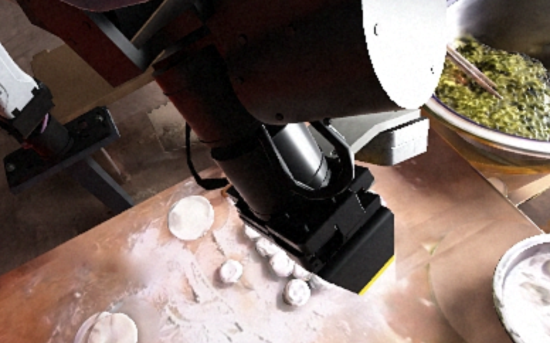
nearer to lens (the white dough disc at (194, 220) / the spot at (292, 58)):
the spot at (292, 58)
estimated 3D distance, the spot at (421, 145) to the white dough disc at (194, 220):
32 cm
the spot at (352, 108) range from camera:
12 cm
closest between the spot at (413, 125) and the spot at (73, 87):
the spot at (413, 125)
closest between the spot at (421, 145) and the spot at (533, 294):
the spot at (421, 145)
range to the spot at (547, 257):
41 cm
